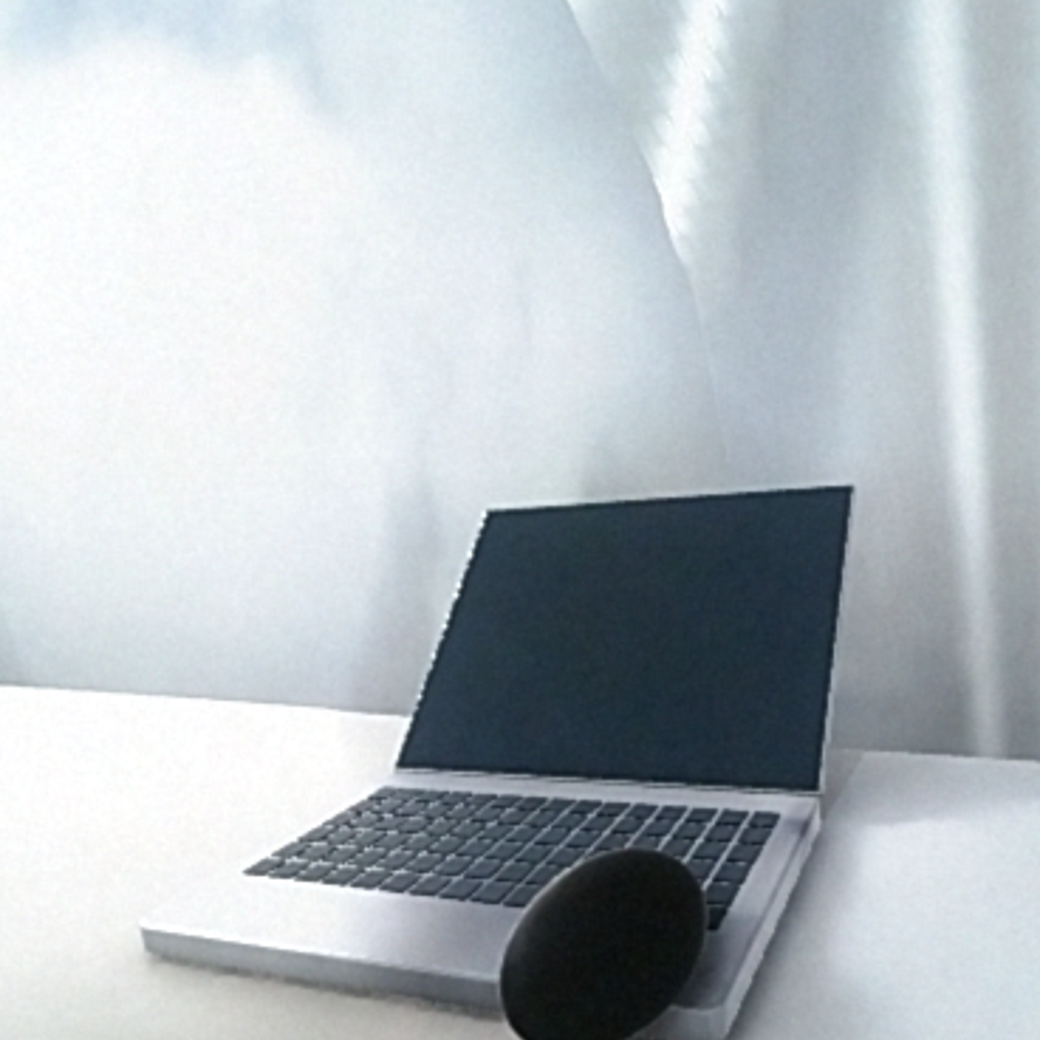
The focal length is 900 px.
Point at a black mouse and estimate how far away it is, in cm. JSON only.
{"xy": [614, 950], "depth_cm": 26.7}
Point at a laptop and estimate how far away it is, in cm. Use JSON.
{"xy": [549, 707], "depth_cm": 50.9}
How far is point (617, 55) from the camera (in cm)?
66.1
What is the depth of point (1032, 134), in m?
0.548
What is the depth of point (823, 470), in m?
0.649
